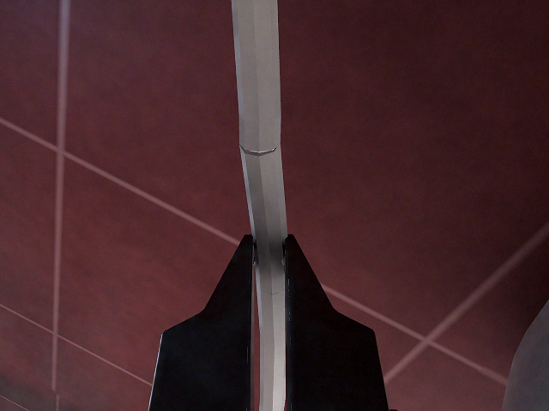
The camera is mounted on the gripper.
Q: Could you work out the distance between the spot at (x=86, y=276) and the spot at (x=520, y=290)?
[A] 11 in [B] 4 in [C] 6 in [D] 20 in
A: D
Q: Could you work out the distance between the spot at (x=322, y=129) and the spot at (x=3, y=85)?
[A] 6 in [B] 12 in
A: B
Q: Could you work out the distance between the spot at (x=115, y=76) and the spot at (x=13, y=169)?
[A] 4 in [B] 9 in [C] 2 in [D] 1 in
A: B
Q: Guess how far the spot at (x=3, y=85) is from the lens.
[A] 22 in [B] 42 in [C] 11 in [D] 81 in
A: A
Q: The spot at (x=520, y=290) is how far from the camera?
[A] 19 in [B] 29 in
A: A
